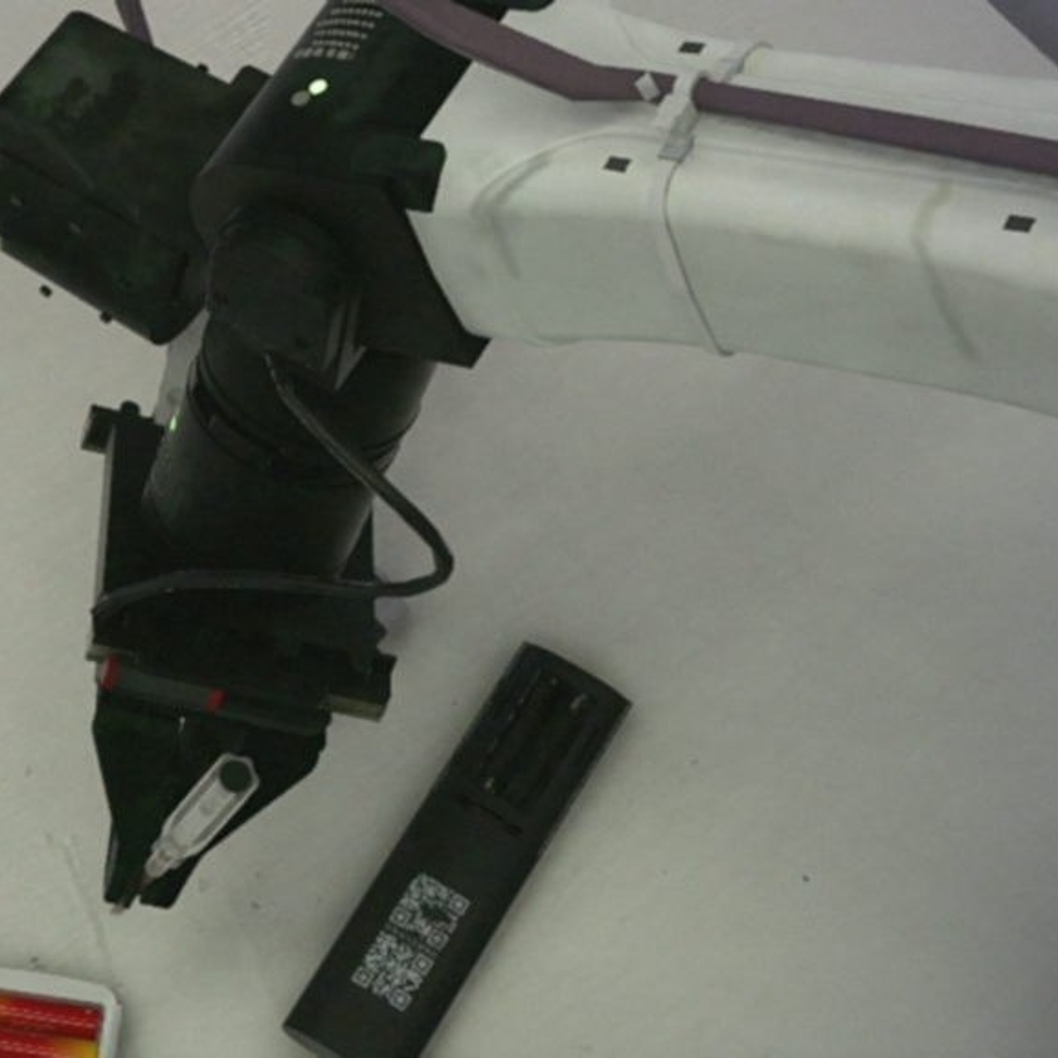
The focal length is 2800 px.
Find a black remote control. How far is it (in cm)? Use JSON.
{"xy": [427, 939], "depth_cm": 85.5}
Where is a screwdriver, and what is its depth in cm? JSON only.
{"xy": [197, 832], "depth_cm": 71.6}
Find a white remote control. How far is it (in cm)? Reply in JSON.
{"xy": [37, 985], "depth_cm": 84.4}
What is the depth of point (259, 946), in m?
0.87
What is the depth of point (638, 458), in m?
0.95
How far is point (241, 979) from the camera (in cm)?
86.3
